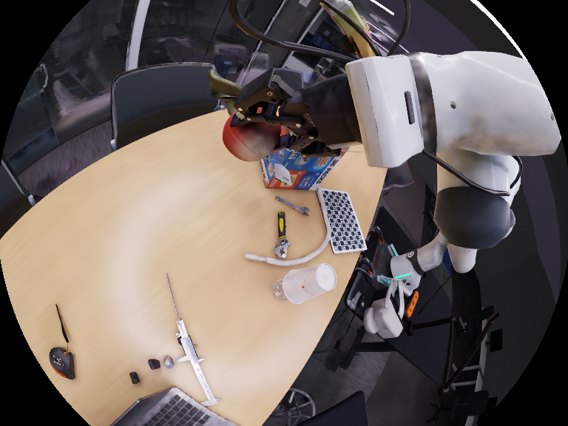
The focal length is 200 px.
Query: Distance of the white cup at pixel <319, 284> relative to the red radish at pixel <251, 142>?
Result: 300 millimeters
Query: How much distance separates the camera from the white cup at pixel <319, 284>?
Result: 383 millimeters
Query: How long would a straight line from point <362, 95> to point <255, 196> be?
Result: 610 millimeters
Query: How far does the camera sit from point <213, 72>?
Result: 226 millimeters
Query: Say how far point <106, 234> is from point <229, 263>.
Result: 363 millimeters
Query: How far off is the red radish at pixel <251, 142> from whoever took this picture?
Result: 236 millimeters
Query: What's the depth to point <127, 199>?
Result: 446 millimeters
